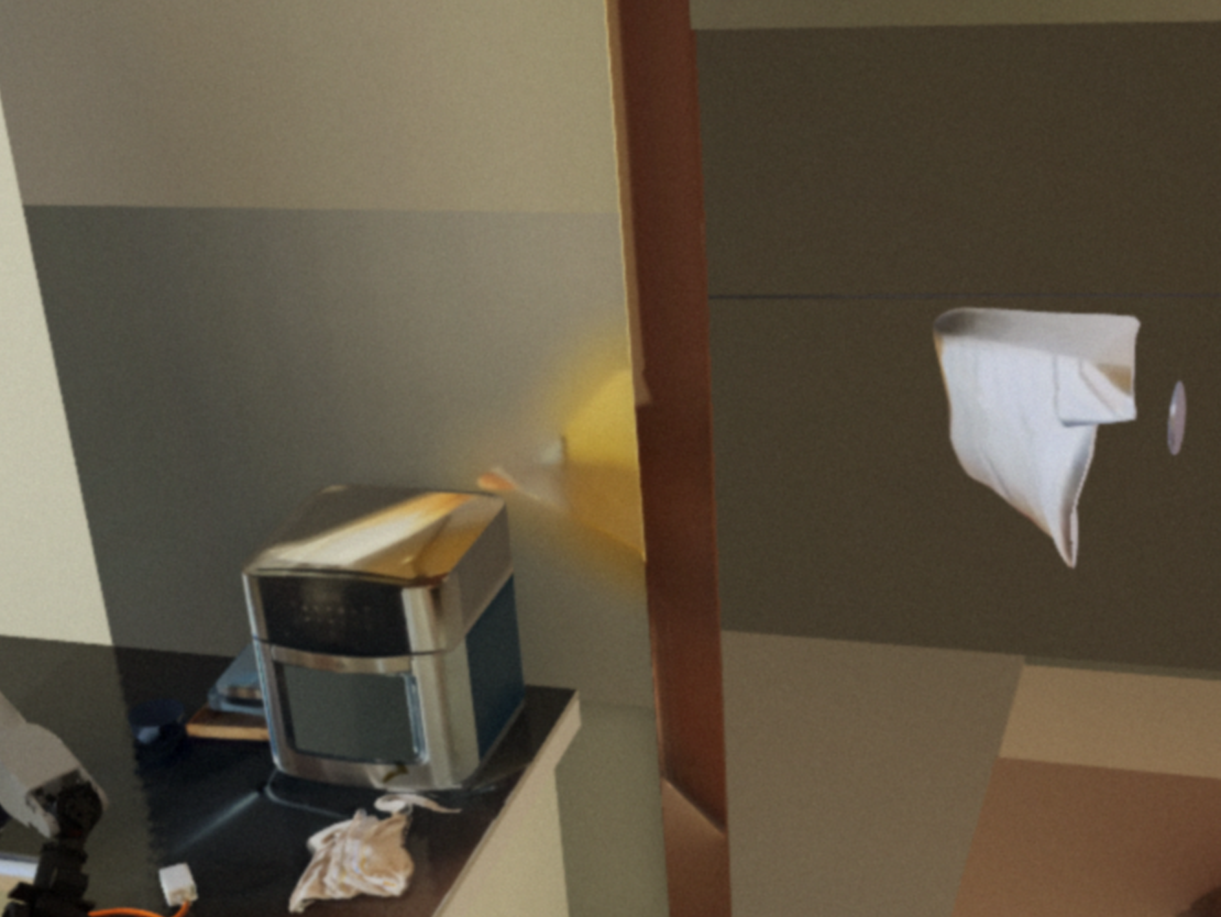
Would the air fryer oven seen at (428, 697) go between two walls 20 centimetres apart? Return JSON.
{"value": false}

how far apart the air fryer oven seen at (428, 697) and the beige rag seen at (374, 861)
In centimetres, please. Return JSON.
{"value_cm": 25}

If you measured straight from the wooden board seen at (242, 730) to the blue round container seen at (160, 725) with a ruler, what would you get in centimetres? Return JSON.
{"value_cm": 16}

